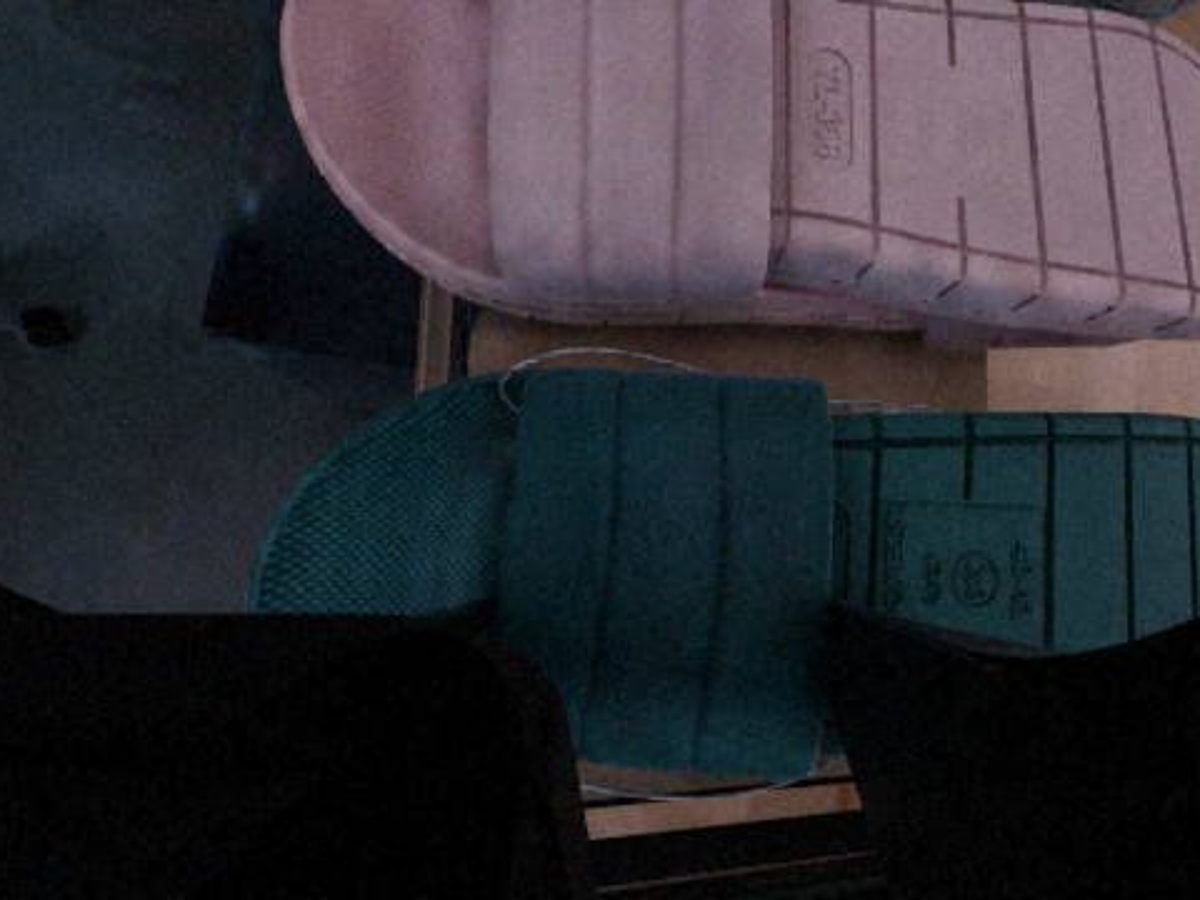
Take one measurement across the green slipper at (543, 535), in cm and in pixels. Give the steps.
Real span ≈ 12.9 cm
Opposite edges: (308, 468), (826, 617)
Span in the image = √((826 − 308)² + (617 − 468)²) = 539 px
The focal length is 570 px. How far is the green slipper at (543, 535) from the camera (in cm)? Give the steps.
Depth = focal length × real span ÷ span in the image = 570 × 12.9 ÷ 539 = 13.6 cm
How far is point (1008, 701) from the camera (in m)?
0.061
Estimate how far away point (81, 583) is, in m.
0.958
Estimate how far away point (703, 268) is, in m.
0.148
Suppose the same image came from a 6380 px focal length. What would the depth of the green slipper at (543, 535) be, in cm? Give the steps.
Depth = focal length × real span ÷ span in the image = 6380 × 12.9 ÷ 539 = 152.7 cm
